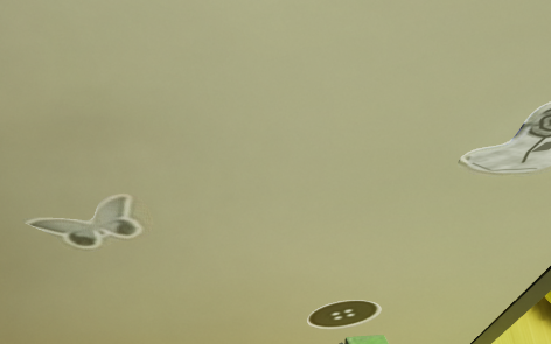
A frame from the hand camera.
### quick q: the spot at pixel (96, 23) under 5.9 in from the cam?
no

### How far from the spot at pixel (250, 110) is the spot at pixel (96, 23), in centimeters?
I'd say 7.3 cm.

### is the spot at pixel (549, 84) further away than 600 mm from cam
no

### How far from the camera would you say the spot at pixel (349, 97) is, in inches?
That's 11.7 in.

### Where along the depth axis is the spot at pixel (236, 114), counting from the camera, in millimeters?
The spot at pixel (236, 114) sits about 297 mm away.

